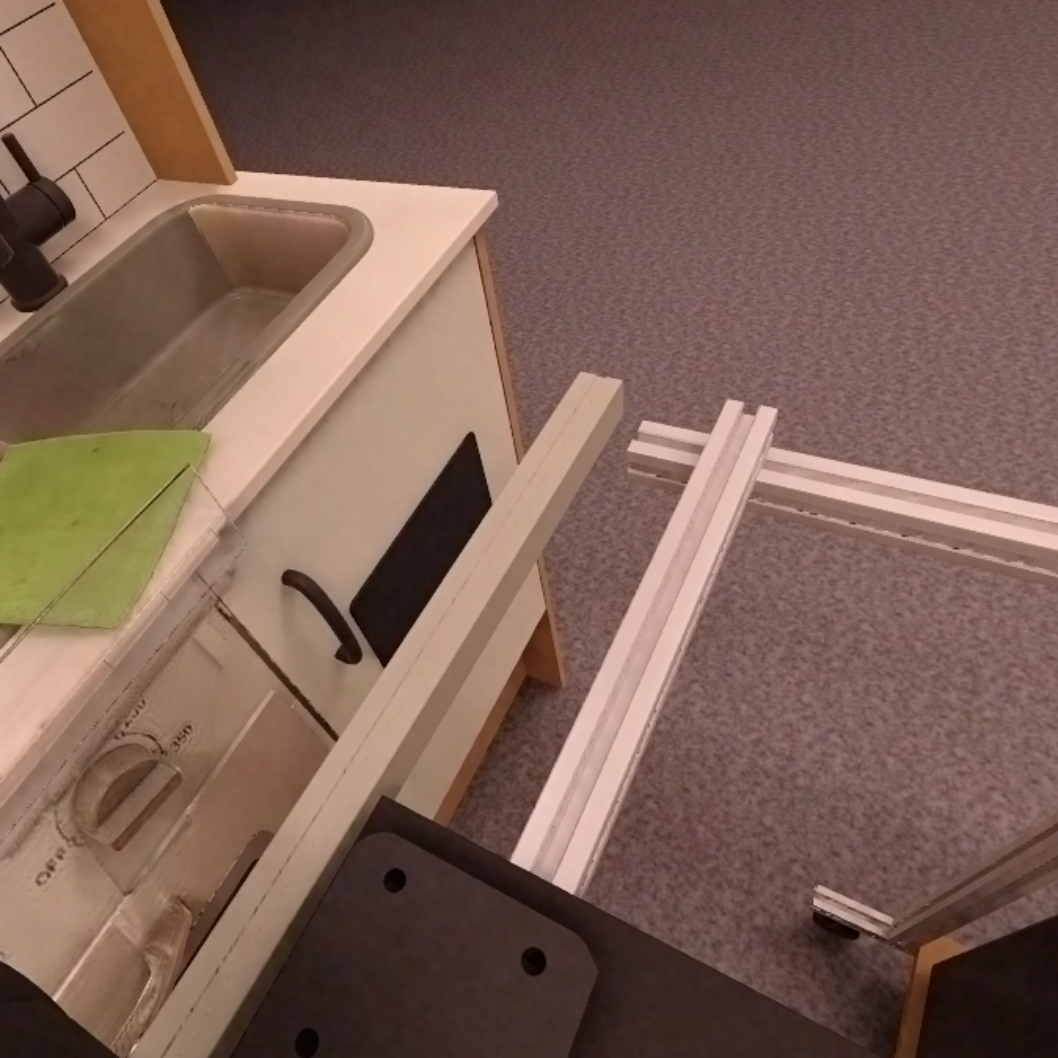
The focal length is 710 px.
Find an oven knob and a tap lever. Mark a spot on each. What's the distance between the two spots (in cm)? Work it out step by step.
Oven knob: pixel (123, 784), depth ≈ 29.6 cm
Tap lever: pixel (43, 184), depth ≈ 43.3 cm
Difference across the image ≈ 34.3 cm
Depth difference = 43.3 - 29.6 = 13.7 cm
Distance = sqrt(difference across the image^2 + depth difference^2) = sqrt(34.3^2 + 13.7^2) = 36.9 cm
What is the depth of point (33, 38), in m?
0.435
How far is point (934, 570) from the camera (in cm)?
91.8
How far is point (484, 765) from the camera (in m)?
0.885
